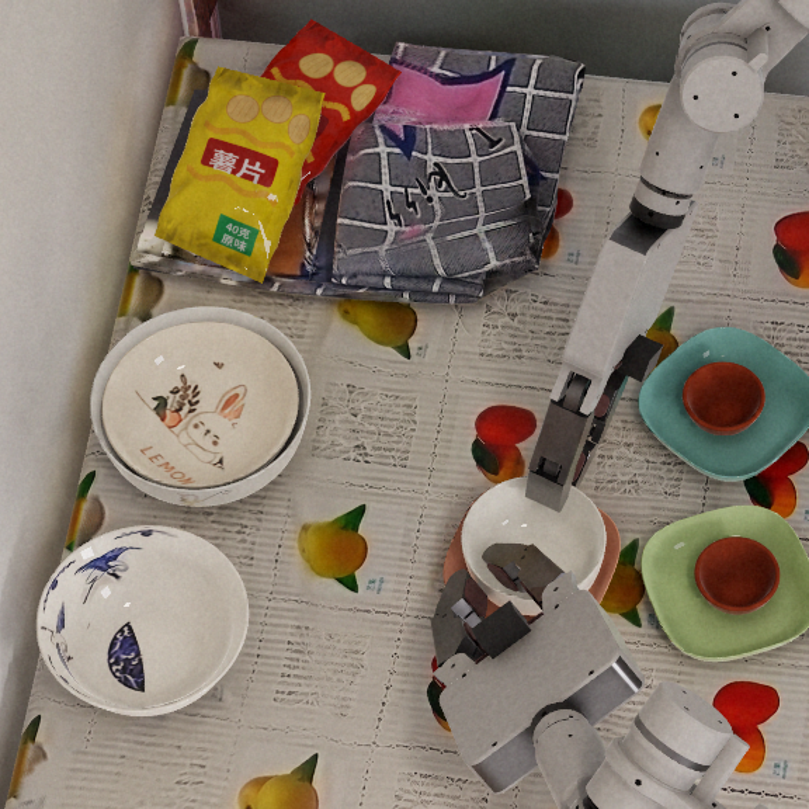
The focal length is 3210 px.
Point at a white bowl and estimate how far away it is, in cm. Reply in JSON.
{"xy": [232, 419], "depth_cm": 295.7}
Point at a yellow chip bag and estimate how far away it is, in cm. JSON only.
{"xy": [231, 187], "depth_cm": 300.2}
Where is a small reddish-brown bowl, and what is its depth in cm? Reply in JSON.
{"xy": [725, 409], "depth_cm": 292.9}
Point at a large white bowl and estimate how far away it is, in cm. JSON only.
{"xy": [166, 493], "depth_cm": 286.4}
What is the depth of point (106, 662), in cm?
282.0
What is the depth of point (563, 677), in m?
2.55
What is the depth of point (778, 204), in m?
3.06
